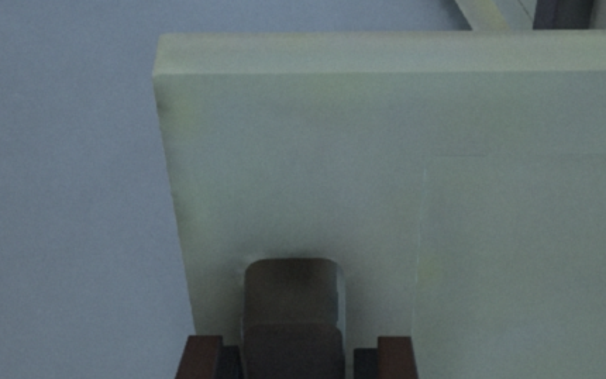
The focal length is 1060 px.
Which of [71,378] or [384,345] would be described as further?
[71,378]

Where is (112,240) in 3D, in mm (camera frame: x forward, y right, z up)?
(311, -55, -15)

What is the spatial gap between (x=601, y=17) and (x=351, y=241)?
0.517 ft

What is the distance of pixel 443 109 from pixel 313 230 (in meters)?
0.024

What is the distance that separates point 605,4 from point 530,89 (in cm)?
16.0

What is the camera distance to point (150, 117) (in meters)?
0.346

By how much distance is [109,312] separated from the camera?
11.53 inches

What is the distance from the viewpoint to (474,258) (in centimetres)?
13.1

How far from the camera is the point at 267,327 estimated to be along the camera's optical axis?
0.124 metres

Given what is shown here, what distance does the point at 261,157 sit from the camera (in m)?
0.117

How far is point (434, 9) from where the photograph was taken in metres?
0.382

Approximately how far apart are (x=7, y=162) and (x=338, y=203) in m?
0.232

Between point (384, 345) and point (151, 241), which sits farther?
point (151, 241)

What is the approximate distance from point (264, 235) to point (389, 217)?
1.5cm

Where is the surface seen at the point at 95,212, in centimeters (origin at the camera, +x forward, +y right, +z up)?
(31.9, -6.2, -0.7)

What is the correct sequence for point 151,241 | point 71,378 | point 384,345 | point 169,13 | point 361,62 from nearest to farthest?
point 361,62 < point 384,345 < point 71,378 < point 151,241 < point 169,13

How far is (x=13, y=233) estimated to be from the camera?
314 mm

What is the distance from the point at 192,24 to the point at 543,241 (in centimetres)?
26.8

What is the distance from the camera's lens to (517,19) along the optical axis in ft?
1.033

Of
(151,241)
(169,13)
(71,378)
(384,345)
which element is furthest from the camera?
(169,13)

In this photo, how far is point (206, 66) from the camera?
109 mm

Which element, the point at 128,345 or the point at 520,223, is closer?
the point at 520,223

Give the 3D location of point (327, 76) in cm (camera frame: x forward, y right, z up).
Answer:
(10.9, 0.3, 1.2)
